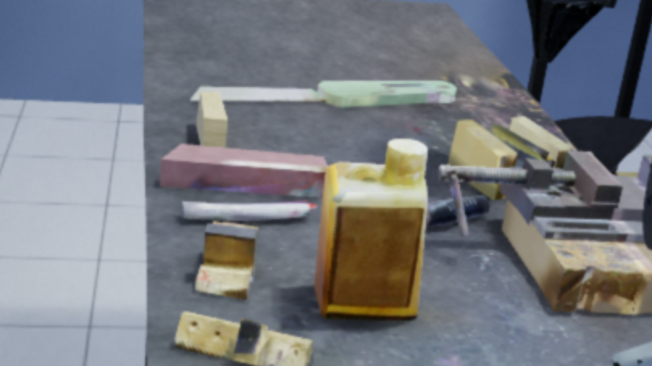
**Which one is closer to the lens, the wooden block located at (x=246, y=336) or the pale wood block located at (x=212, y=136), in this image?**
the wooden block

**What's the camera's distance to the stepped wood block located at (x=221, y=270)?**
91.2cm

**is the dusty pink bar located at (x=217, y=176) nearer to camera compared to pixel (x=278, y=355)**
no

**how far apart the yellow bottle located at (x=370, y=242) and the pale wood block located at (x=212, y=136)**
34.6cm

